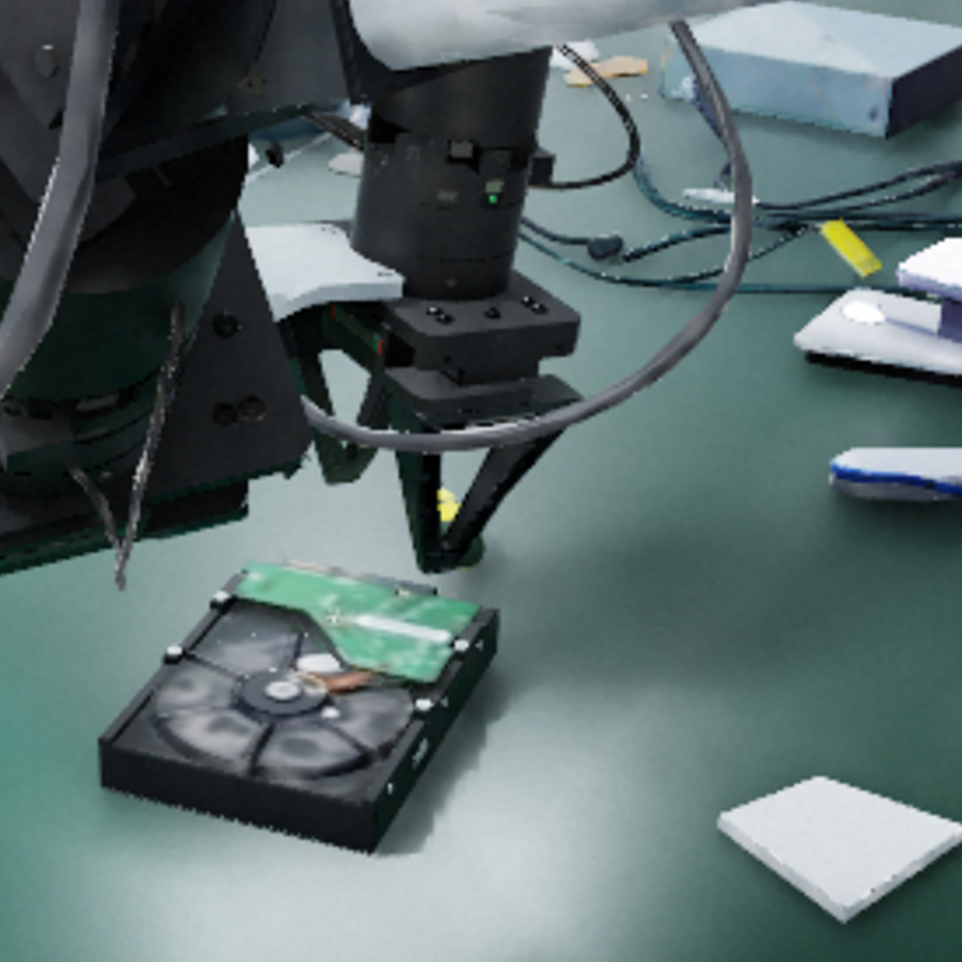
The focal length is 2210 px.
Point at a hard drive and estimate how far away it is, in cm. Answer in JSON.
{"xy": [274, 680], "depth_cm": 79.1}
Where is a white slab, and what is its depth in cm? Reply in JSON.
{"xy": [816, 837], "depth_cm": 73.5}
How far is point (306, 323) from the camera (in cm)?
80.5
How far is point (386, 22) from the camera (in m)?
0.279
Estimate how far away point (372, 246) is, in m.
0.749
